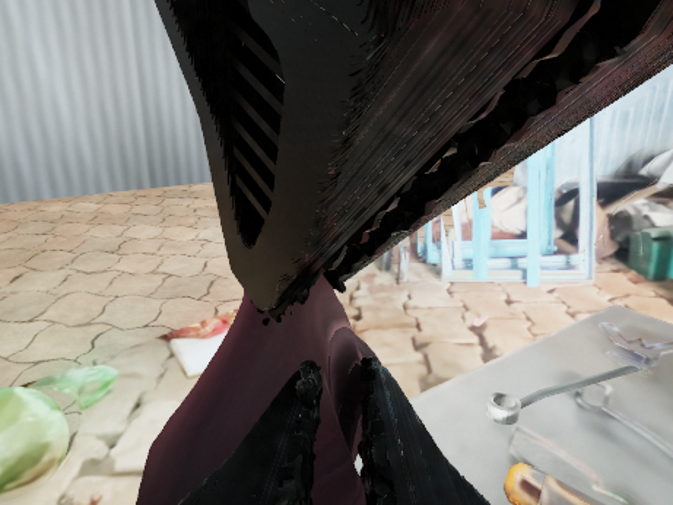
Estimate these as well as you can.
* **the spot at pixel column 205, row 12 camera depth:** 74 mm
* **Euclidean the spot at pixel column 231, row 448–the spot at pixel column 288, row 337:** 22 mm
* **camera-to-small silver spanner at column 510, row 406 distance:** 448 mm
* **line length the small silver spanner at column 510, row 406 to the spot at pixel column 232, row 107:** 436 mm
* **distance from the spot at pixel column 243, row 190 to the spot at pixel column 464, row 153:** 39 mm
* **the spot at pixel column 243, row 190 depth value:** 86 mm
